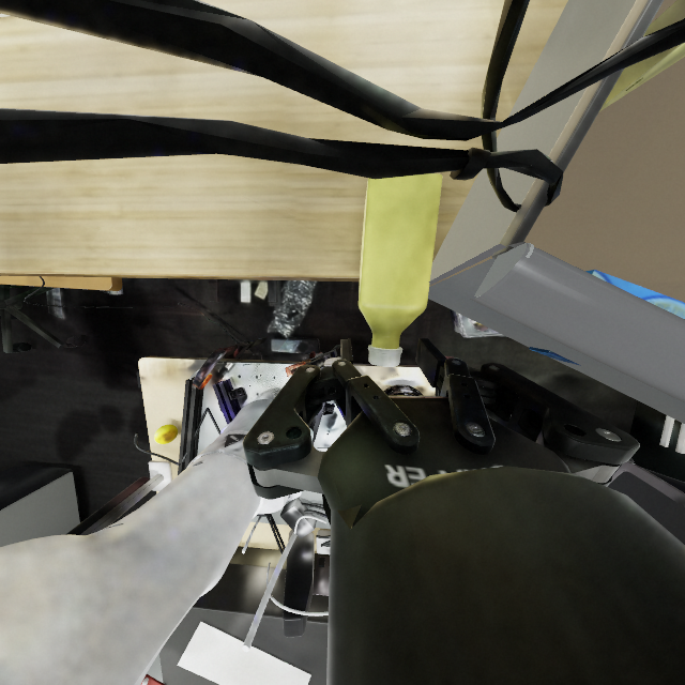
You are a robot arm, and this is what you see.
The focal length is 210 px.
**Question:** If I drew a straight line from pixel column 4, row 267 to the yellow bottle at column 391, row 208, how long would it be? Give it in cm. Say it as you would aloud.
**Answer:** thirty-nine centimetres

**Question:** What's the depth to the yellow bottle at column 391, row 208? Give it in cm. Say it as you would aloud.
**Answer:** fourteen centimetres

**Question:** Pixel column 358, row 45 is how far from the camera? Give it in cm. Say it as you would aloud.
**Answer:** sixteen centimetres

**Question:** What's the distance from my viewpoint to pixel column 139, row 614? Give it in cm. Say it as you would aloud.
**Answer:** twelve centimetres

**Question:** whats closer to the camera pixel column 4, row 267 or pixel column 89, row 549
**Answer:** pixel column 89, row 549

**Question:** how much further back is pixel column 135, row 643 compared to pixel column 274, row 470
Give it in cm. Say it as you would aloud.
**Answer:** four centimetres

